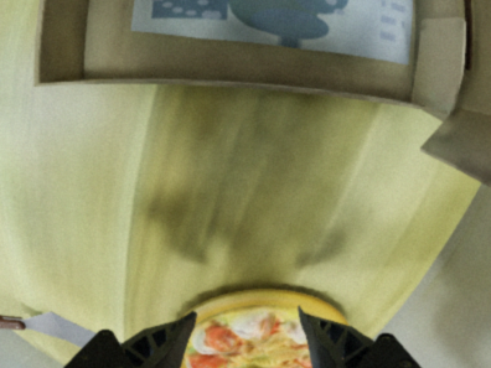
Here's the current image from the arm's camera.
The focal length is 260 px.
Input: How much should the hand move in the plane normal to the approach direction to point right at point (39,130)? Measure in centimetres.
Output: 17.1 to the left / 11.7 up
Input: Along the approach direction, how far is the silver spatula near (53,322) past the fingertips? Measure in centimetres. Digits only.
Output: 10.6
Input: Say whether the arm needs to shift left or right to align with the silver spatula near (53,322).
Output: left
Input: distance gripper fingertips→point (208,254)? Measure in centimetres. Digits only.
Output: 5.7
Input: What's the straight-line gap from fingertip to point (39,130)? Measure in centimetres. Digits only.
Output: 20.8
